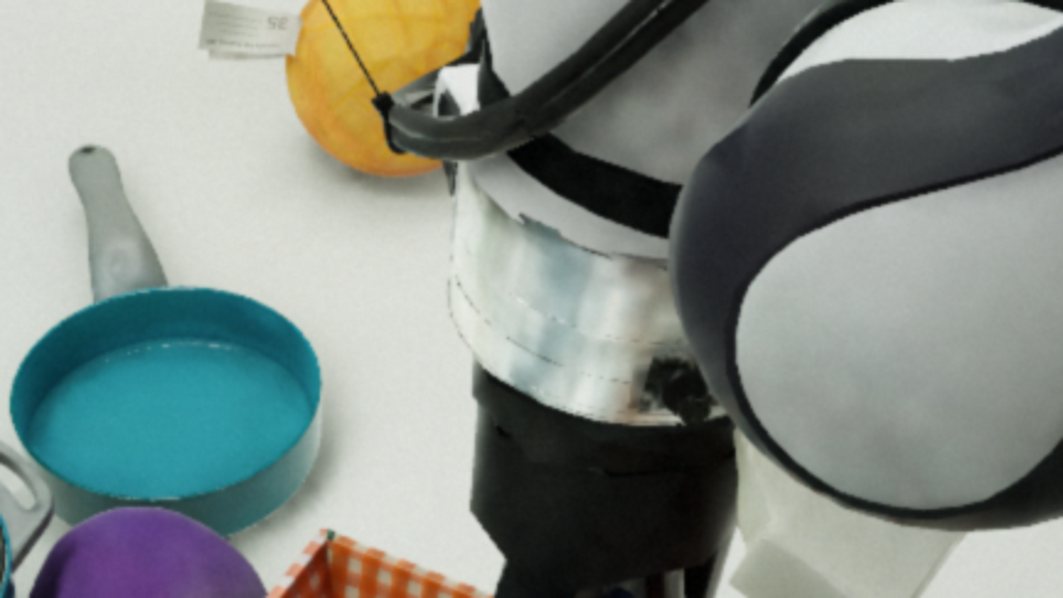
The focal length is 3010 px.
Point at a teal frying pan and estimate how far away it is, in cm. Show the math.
Position in the image: (151, 404)
Opposite edges: (52, 327), (321, 395)
Apparent size = √((321 - 52)² + (395 - 327)²) = 277 px
True size ≈ 10.5 cm
Depth = focal length × true size / apparent size = 3010 × 10.5 / 277 = 114.1 cm
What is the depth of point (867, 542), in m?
0.674
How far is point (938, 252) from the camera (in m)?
0.544
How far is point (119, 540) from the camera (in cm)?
99.2
